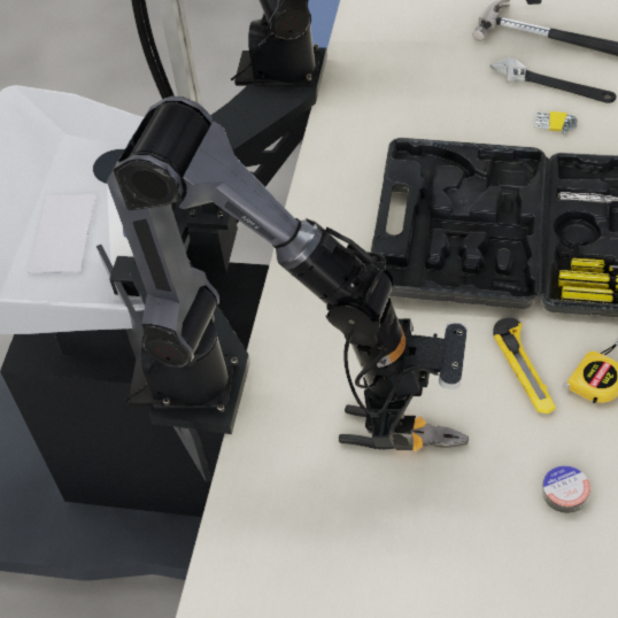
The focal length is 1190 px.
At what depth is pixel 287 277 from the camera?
160.3cm

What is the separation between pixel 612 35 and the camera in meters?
1.844

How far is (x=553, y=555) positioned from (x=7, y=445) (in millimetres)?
1283

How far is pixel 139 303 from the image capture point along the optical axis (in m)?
1.631

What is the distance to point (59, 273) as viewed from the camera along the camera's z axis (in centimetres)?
167.6

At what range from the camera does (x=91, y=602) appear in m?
2.150

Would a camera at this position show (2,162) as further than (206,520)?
Yes

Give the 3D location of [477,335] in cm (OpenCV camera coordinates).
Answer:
(21.3, 3.4, 151.9)

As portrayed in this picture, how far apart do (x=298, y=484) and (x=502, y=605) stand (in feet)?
0.895

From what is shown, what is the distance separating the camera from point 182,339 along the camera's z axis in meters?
1.336

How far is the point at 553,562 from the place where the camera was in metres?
1.325

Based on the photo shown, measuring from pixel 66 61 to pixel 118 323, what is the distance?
5.387 ft

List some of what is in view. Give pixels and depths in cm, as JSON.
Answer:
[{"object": "yellow tape measure", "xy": [605, 386], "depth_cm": 143.2}, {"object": "flat rectangular slab", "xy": [75, 218], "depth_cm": 173.3}, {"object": "black toolbox", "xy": [471, 203], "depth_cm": 162.7}, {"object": "electrical tape roll", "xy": [569, 492], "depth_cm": 135.6}, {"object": "adjustable wrench", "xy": [508, 69], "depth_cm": 180.1}]

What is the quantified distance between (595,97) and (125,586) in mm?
1182

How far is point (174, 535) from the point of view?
214.1 cm

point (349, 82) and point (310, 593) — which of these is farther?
point (349, 82)

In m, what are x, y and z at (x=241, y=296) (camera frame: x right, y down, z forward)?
(-0.109, -0.019, 1.920)

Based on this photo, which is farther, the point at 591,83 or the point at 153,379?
the point at 591,83
